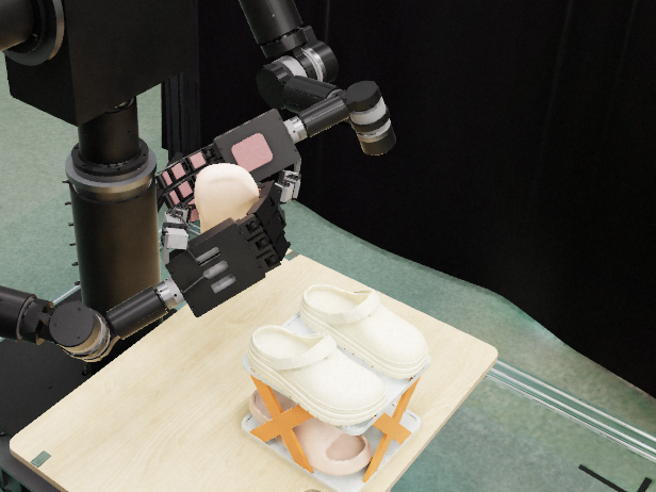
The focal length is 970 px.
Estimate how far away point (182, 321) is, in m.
2.06
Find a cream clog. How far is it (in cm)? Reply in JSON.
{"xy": [330, 374], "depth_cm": 159.9}
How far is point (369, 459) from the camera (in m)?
1.71
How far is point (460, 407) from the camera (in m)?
2.74
